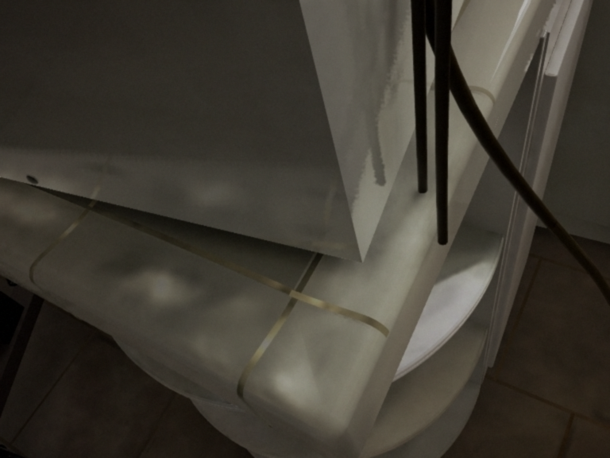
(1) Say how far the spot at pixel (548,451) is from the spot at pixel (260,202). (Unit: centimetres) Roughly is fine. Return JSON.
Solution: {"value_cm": 104}
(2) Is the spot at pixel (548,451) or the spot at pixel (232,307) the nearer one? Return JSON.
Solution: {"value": "spot at pixel (232,307)"}
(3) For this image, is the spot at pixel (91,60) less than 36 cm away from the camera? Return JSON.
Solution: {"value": true}
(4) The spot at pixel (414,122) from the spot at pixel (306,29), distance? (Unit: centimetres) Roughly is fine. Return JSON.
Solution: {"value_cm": 15}
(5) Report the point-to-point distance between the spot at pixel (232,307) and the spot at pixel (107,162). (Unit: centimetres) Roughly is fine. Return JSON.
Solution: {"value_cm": 10}
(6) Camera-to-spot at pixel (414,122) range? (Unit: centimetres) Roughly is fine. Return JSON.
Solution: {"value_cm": 29}
